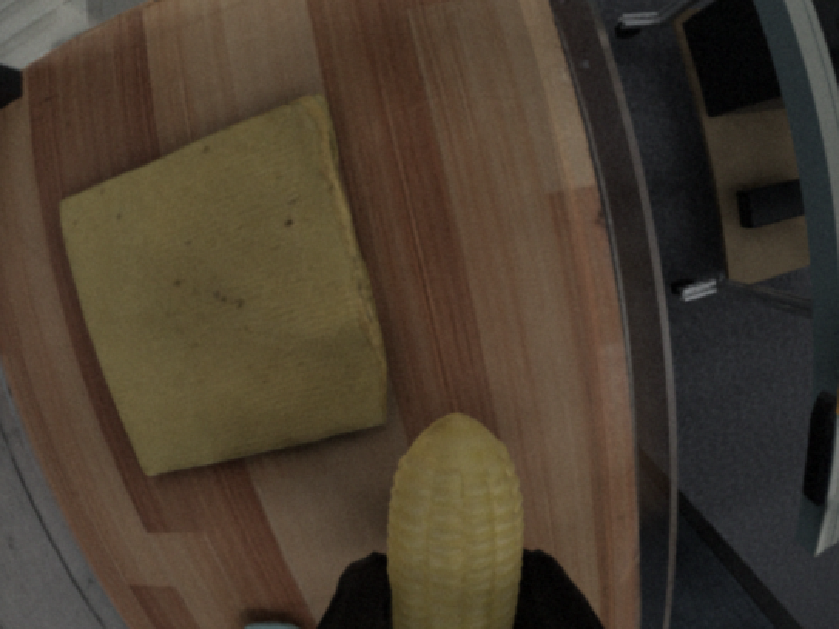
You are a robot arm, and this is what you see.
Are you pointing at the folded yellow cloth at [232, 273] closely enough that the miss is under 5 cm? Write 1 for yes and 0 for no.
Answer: 0
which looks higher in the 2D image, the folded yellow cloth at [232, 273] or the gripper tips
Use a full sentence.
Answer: The folded yellow cloth at [232, 273] is higher in the 2D image.
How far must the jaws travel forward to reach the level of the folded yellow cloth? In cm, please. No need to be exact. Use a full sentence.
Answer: The approach-axis offset between the TCP and the folded yellow cloth is 4 cm.
